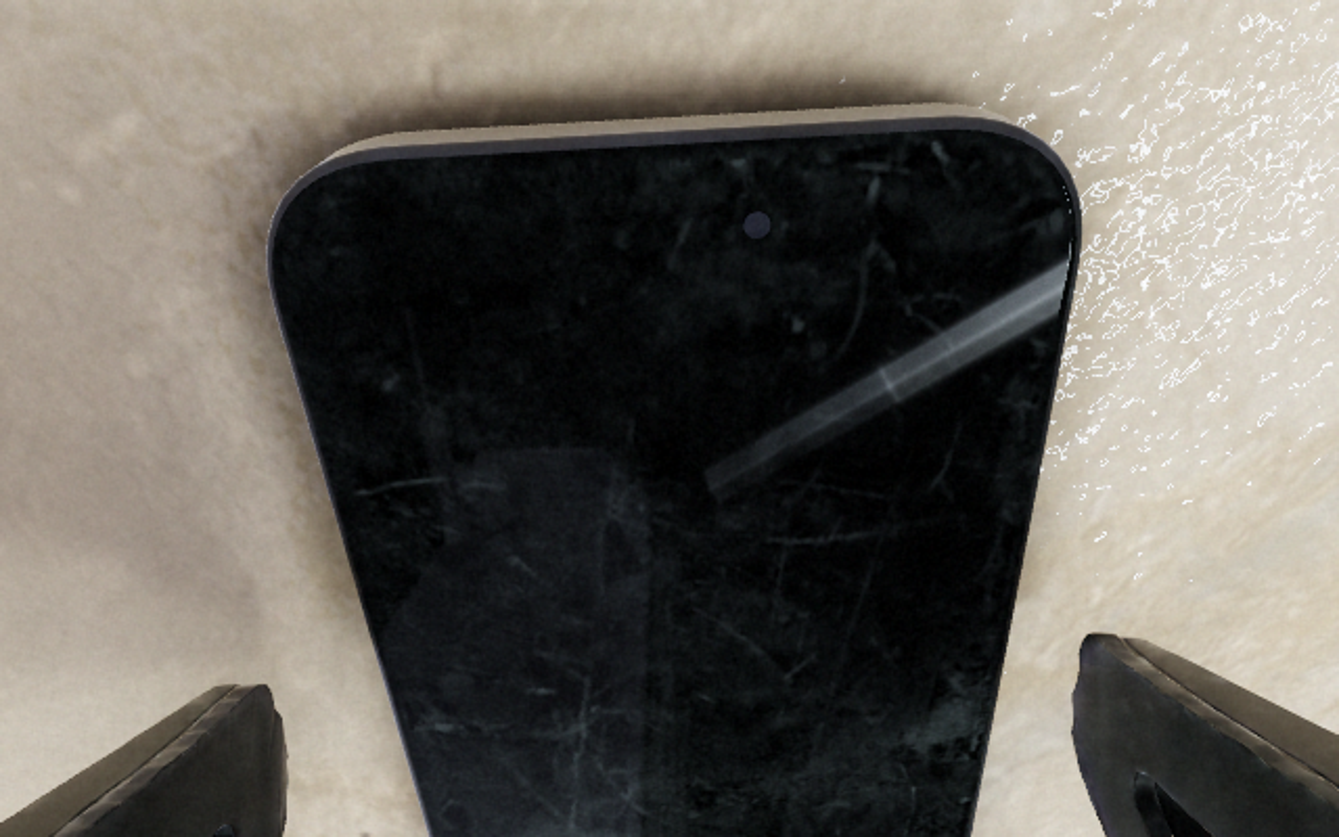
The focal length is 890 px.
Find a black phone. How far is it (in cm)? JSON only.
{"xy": [611, 614], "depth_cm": 9.7}
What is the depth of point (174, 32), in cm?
7.8
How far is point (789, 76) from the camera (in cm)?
8.1
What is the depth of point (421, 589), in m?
0.095
